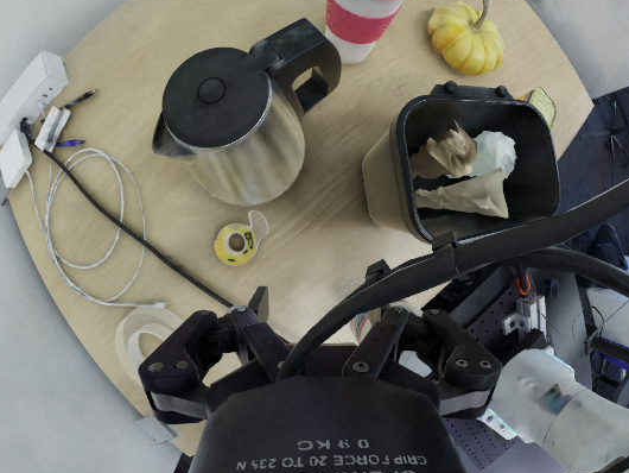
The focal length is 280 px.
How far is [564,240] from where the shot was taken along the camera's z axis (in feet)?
0.099

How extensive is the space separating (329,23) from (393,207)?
238 mm

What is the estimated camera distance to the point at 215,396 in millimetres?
81

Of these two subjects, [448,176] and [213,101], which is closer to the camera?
[213,101]

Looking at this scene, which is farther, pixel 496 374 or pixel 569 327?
pixel 569 327

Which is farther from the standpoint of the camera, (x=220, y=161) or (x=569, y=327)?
(x=569, y=327)

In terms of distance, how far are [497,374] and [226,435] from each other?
9.5 centimetres

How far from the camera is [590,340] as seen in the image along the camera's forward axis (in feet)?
1.529

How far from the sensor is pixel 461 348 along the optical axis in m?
0.100

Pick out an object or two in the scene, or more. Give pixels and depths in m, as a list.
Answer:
- yellow pumpkin (481, 50): 0.310 m
- small tape dispenser (223, 246): 0.338 m
- white box (45, 79): 0.263 m
- brown crumpled paper (453, 152): 0.239 m

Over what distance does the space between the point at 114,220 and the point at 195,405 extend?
352 millimetres

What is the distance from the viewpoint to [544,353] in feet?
1.154

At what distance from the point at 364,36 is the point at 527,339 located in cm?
53.6

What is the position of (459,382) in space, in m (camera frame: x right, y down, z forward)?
(0.054, 0.054, 0.087)

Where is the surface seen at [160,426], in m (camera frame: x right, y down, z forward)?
(-0.257, 0.320, 0.356)

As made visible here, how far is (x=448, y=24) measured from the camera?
30.9 cm

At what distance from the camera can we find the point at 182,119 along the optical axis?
16.4 cm

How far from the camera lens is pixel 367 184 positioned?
342 millimetres
